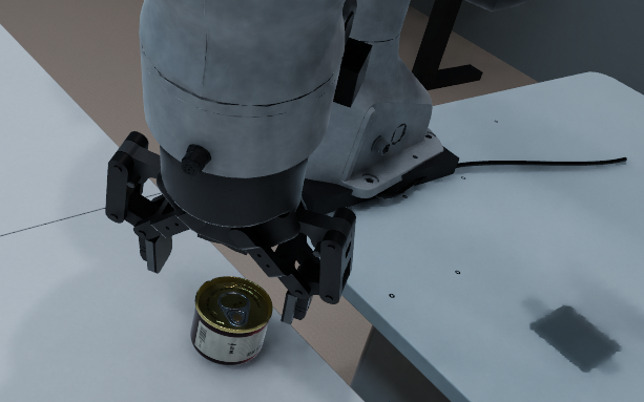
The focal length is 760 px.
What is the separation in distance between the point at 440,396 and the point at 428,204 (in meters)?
0.205

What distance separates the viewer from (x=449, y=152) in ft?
2.654

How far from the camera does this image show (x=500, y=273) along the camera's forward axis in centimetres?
69.2

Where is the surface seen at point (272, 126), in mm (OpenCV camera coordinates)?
(-20, -31, 317)

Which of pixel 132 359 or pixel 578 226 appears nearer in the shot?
pixel 132 359

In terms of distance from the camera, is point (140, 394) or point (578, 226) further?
point (578, 226)

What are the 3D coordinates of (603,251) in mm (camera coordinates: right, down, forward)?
(281, 50, 763)

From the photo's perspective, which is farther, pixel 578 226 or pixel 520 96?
pixel 520 96

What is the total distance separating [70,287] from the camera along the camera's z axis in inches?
21.44

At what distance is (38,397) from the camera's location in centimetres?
46.4

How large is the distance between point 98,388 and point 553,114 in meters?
0.730

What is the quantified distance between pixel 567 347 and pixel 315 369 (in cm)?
22.7

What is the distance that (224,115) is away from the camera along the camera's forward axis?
30.8 cm

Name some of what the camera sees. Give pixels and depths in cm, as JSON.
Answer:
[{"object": "food can", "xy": [224, 335], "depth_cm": 49.8}]

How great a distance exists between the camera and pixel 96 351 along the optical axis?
503mm

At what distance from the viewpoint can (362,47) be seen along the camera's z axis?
1.339ft

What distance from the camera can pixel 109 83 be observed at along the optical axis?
2.330 m

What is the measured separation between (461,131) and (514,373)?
0.383 meters
